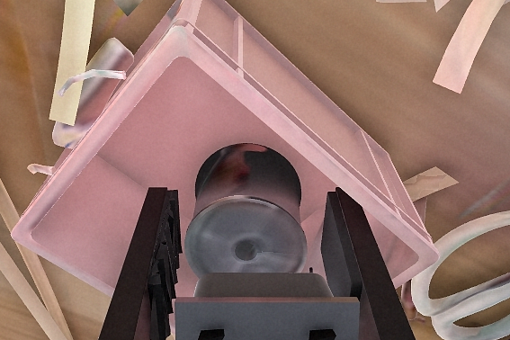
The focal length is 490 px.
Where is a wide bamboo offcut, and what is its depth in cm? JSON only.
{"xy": [439, 180], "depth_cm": 21.1}
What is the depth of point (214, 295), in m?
0.078
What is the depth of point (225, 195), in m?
0.179
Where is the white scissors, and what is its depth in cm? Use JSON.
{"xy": [508, 285], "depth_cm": 24.1}
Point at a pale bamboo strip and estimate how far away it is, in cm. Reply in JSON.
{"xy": [52, 334], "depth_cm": 26.5}
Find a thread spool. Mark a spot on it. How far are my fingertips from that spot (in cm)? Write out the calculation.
Where the fingertips would meet: pixel (250, 221), depth ≈ 17.8 cm
Thread spool: pixel (228, 205), depth ≈ 17.6 cm
Forward = object depth - fingertip depth = 17.6 - 17.8 = -0.2 cm
Right of the fingertips ≈ -0.8 cm
Down from the fingertips ≈ -0.6 cm
Distance = √(forward² + right² + down²) = √((-0.2)² + (-0.8)² + (-0.6)²) = 1.0 cm
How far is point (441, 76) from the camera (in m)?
0.158
